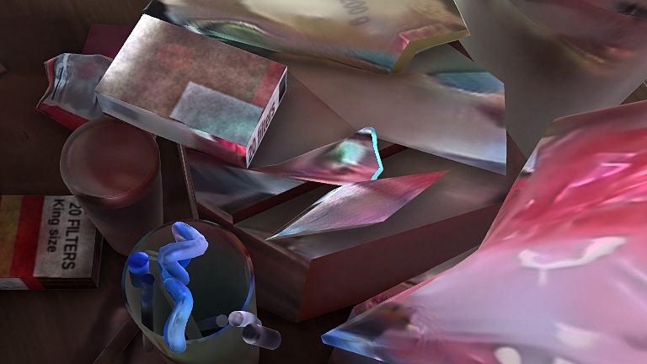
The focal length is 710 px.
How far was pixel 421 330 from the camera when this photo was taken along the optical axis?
1.012ft

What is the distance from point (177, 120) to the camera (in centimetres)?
35.3

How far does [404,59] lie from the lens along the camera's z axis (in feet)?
1.31

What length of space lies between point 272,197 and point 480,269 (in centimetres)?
11.1

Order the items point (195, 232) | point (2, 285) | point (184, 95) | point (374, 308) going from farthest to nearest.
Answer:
point (2, 285) → point (184, 95) → point (374, 308) → point (195, 232)

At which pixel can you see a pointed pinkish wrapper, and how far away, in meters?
[368, 199], 0.357 meters

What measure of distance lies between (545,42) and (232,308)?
0.26m

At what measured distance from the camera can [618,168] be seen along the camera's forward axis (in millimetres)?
357

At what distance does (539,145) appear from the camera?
0.40 metres

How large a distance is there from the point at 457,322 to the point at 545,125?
0.24 metres

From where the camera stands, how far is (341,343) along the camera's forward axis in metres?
0.32

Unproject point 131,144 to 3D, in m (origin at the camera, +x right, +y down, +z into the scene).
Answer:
(-0.109, -0.021, 0.402)

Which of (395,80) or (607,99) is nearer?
(395,80)

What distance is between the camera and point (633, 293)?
0.912 feet

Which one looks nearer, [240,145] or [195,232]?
[195,232]

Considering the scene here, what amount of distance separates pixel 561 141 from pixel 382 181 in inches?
4.32

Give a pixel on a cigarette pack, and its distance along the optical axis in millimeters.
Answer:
(223, 78), 366 millimeters

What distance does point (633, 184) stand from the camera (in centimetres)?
33.5

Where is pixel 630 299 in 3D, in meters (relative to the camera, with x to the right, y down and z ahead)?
(0.120, 0.046, 0.277)
